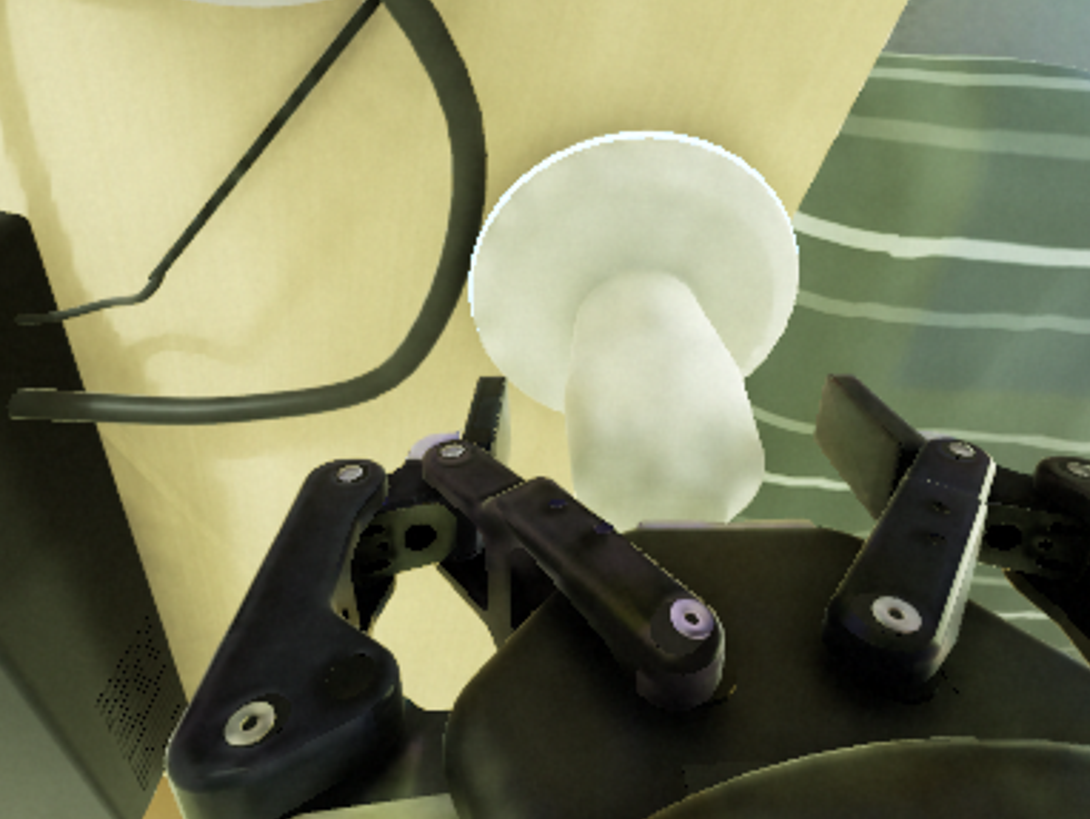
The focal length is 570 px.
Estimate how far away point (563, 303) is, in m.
0.203
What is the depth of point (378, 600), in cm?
10.7
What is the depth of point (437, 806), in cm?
6.3
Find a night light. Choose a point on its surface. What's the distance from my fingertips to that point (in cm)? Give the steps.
Where the fingertips would meet: at (658, 389), depth ≈ 16.9 cm
Night light: at (671, 226), depth ≈ 18.7 cm
Forward = object depth - fingertip depth = 18.7 - 16.9 = 1.8 cm
Right of the fingertips ≈ 0.8 cm
Down from the fingertips ≈ -5.2 cm
Distance = sqrt(forward^2 + right^2 + down^2) = sqrt(1.8^2 + 0.8^2 + (-5.2)^2) = 5.6 cm
